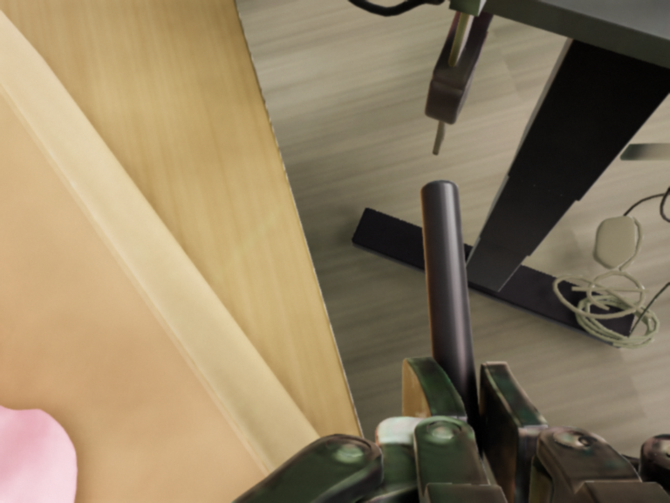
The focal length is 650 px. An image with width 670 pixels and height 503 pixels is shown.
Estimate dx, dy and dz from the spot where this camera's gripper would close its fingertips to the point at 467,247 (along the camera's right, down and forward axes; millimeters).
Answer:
(205, -46, 1000)

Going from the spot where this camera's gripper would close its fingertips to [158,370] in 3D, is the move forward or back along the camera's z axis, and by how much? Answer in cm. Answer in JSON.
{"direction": "forward", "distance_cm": 2.7}

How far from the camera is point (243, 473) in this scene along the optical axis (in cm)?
18.5

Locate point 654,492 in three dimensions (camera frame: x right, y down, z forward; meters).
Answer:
(0.048, 0.036, 0.098)

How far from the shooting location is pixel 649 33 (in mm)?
346

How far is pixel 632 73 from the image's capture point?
18.93 inches

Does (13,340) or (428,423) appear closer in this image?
(428,423)

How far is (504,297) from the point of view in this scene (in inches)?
44.79

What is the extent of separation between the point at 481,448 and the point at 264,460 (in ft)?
0.212

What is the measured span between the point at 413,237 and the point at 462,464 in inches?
42.36

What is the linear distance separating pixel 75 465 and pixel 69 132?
0.640 feet

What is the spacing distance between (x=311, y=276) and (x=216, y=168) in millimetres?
114

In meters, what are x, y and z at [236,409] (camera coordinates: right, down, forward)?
(-0.031, 0.050, 0.208)

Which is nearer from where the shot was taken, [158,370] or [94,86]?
[158,370]

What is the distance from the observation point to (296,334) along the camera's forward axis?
45.7cm

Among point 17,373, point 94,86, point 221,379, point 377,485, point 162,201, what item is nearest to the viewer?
point 377,485

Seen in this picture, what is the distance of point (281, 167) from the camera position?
19.49 inches

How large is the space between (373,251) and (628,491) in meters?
1.094

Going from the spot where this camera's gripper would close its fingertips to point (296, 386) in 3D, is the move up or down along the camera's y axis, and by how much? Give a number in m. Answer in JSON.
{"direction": "down", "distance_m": 0.054}

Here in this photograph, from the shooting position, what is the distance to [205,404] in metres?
0.191

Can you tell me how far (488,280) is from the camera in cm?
110.4

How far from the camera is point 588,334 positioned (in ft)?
3.662

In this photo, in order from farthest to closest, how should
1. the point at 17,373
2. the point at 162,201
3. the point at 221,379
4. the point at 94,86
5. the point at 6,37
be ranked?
the point at 94,86
the point at 162,201
the point at 6,37
the point at 221,379
the point at 17,373

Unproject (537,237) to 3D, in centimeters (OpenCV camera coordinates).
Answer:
(26.1, -1.9, 83.8)

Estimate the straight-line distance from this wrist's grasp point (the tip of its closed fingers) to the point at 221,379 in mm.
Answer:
88

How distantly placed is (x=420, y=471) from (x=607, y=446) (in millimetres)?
35

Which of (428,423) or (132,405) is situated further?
(132,405)
